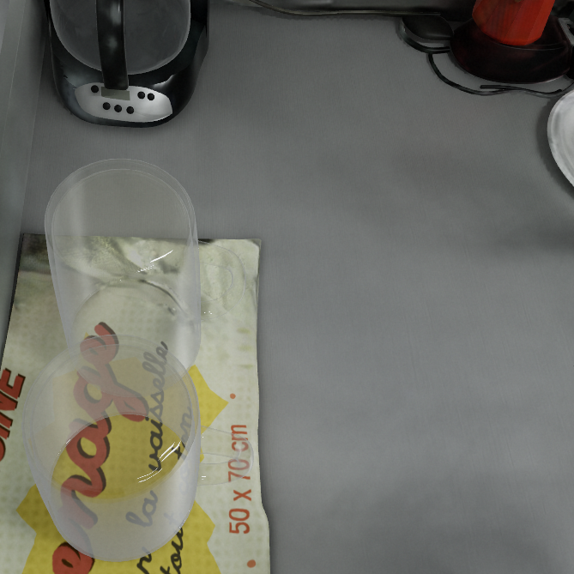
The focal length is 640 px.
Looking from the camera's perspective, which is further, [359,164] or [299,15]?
[299,15]

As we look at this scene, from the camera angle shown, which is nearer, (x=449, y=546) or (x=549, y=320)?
(x=449, y=546)

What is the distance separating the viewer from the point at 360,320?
2.288 feet

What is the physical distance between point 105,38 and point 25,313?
29.0 cm

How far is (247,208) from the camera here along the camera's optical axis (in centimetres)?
74.2

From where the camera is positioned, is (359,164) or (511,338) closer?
(511,338)

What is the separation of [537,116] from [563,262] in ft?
0.770

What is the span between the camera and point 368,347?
26.93 inches

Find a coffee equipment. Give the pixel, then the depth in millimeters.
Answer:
(113, 9), 635 millimeters

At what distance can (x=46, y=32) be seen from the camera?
2.688 feet

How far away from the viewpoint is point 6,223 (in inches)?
24.59

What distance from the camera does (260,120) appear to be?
80.8cm

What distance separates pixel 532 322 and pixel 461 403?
0.141 metres

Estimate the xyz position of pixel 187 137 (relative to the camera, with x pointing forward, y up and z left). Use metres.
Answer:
(0.777, 0.181, 0.121)

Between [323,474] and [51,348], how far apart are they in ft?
0.952

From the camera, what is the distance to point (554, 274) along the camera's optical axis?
2.520ft

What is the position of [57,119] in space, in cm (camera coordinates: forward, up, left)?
(75.9, 19.9, 27.3)

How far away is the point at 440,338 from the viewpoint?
2.305 ft
